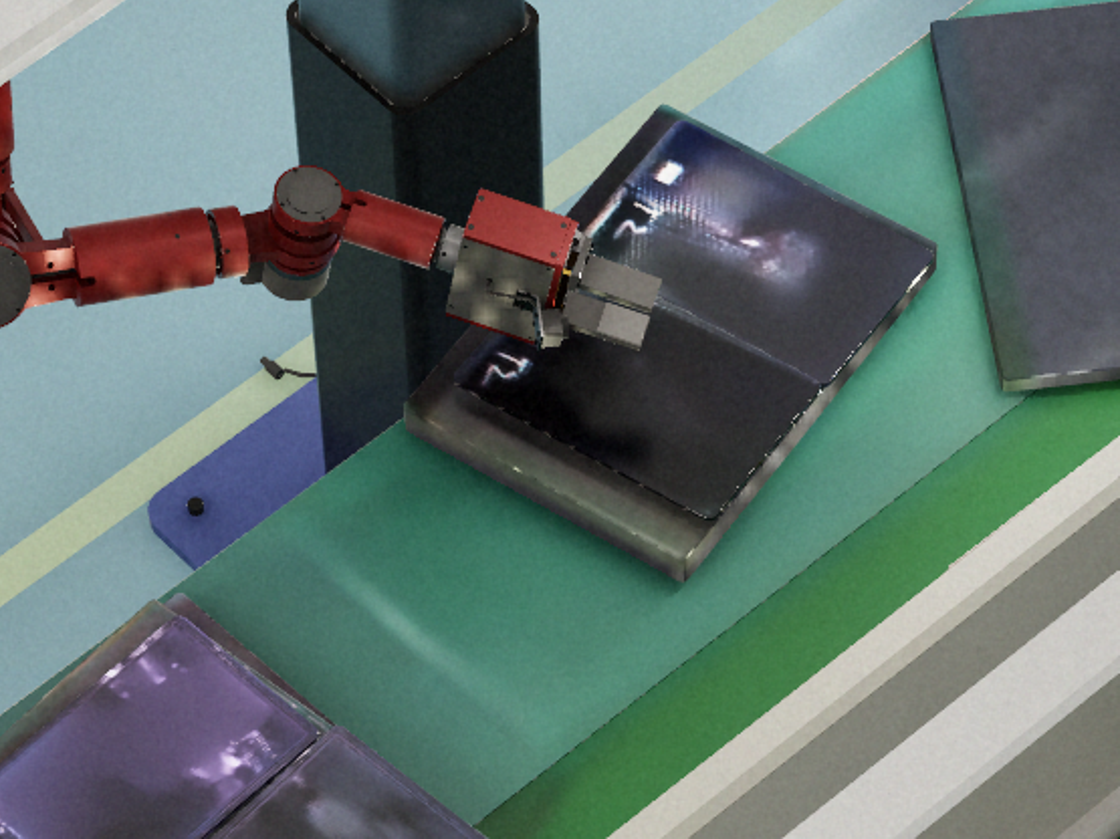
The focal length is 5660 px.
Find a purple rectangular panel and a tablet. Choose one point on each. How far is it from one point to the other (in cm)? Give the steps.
Purple rectangular panel: at (200, 753), depth ≈ 435.8 cm
Tablet: at (721, 212), depth ≈ 469.3 cm
Offset in the image plane ≈ 60.2 cm
Depth offset = 469.3 - 435.8 = 33.5 cm
Total distance = sqrt(offset in the image plane^2 + depth offset^2) = sqrt(60.2^2 + 33.5^2) = 68.9 cm
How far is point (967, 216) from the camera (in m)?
4.719
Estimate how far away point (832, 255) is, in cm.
466.2
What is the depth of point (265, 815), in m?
4.324
